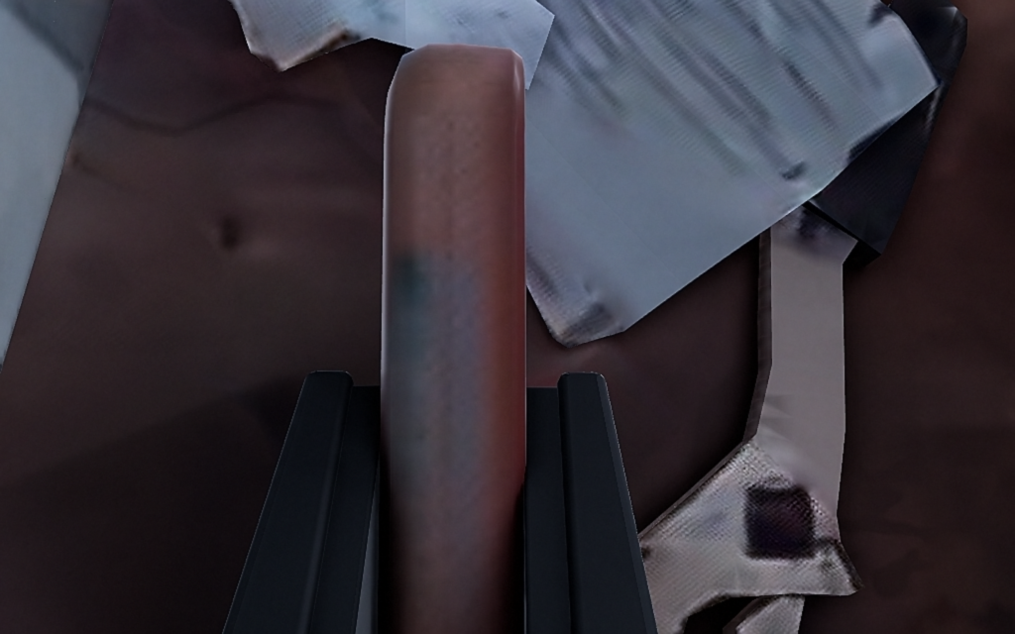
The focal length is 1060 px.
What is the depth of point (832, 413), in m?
0.255
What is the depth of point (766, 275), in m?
0.269
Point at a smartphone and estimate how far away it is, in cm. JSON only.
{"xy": [429, 251], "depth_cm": 8.5}
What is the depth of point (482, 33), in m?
0.266
